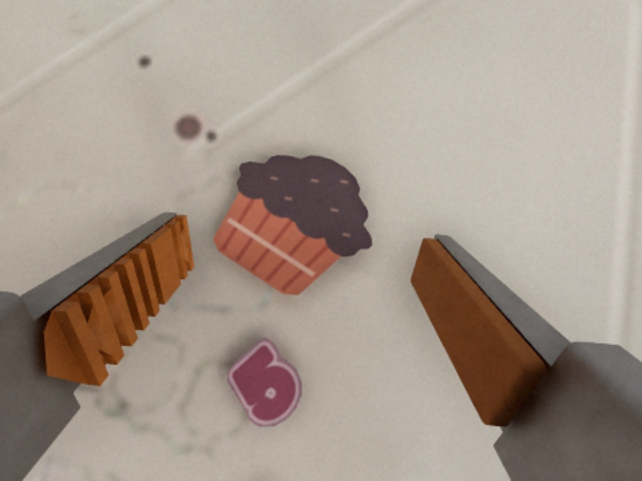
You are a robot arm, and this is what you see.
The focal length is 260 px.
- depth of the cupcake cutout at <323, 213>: 90 millimetres
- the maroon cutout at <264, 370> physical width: 24 millimetres
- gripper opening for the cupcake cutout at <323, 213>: 49 millimetres
